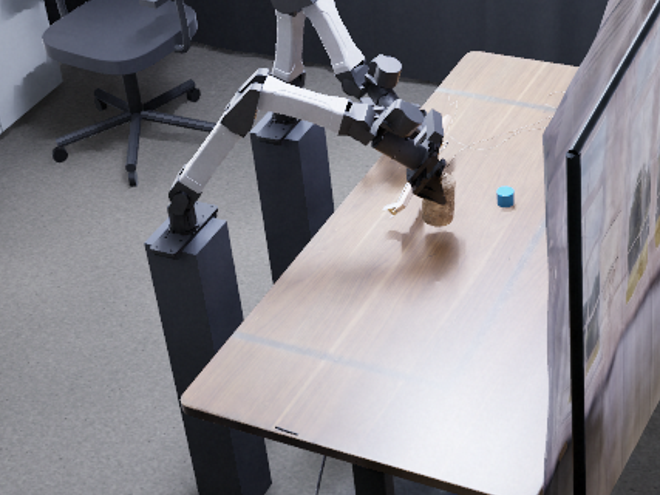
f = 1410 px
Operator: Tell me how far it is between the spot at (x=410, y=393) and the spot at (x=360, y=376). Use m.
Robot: 0.11 m
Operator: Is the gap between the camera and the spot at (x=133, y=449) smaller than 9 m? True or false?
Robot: true
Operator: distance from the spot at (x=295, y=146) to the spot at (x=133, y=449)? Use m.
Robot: 1.02 m
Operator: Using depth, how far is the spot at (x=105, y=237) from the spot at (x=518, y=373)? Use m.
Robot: 2.35 m
